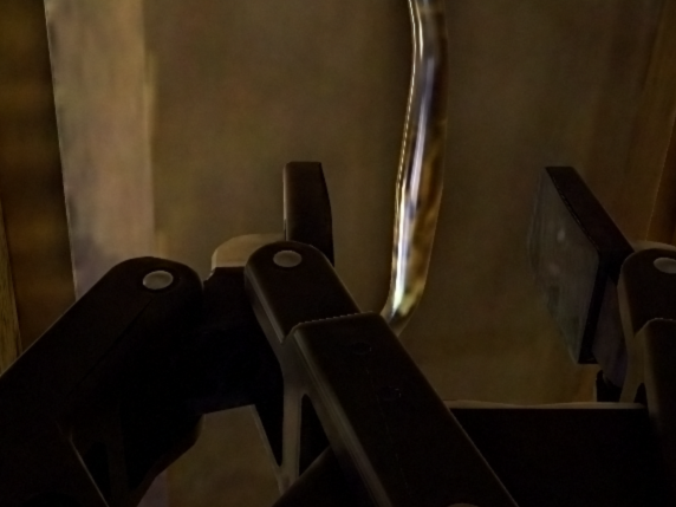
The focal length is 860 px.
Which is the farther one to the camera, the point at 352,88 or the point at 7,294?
the point at 7,294

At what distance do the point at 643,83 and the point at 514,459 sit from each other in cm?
14.1

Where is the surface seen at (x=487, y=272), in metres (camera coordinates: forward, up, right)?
(0.221, -0.005, 0.038)

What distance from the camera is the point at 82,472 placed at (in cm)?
8.6

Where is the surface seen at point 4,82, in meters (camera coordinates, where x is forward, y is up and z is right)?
(0.180, 0.037, -0.071)

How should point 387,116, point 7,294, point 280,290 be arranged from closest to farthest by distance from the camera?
1. point 280,290
2. point 387,116
3. point 7,294

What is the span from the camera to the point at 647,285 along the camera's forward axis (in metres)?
0.124

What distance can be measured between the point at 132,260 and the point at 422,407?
5.2 centimetres

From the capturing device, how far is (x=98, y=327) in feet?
0.354

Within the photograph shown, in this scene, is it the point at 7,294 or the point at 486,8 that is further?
the point at 7,294

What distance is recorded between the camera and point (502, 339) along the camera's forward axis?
0.766 feet

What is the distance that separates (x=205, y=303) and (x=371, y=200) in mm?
83

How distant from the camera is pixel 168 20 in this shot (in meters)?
0.166

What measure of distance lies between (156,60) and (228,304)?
0.221 ft

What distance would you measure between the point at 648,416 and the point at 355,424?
37 millimetres

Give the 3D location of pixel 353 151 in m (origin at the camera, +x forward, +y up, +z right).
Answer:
(0.193, 0.023, 0.004)

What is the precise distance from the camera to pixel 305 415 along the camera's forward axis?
10.4cm

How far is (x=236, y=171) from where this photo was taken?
0.610 ft

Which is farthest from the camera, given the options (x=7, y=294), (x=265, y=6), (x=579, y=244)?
(x=7, y=294)

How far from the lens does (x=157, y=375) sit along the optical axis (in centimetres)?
11.9

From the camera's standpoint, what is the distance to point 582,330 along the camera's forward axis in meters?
0.144
